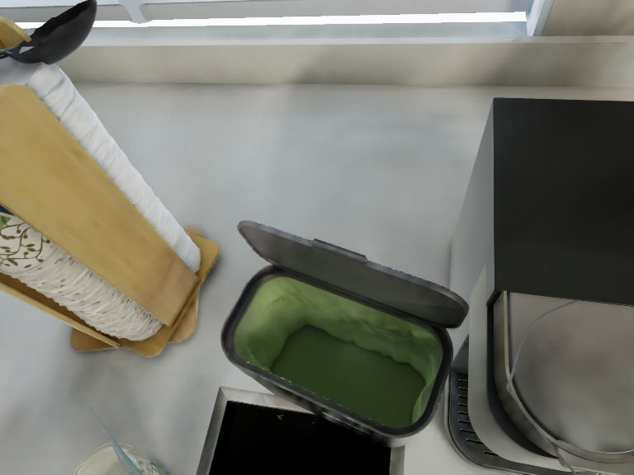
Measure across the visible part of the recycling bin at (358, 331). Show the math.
True size ~ 25.0 cm
Opposite edges: (238, 296), (446, 379)
Size in the image = sqrt((446 - 238)**2 + (379 - 296)**2) = 224 px
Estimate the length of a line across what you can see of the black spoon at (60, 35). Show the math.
True size ~ 8.7 cm
Opposite edges: (19, 62), (96, 13)
Size in the image = sqrt((96 - 19)**2 + (62 - 13)**2) = 91 px
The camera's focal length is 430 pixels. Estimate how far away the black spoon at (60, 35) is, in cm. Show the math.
Distance from the camera = focal length * true size / size in the image = 430 * 8.7 / 91 = 41.1 cm
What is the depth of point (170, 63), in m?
1.007
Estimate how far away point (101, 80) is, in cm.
109.6
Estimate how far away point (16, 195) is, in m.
0.403
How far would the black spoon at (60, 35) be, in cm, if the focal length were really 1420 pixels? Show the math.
Distance from the camera = focal length * true size / size in the image = 1420 * 8.7 / 91 = 135.8 cm
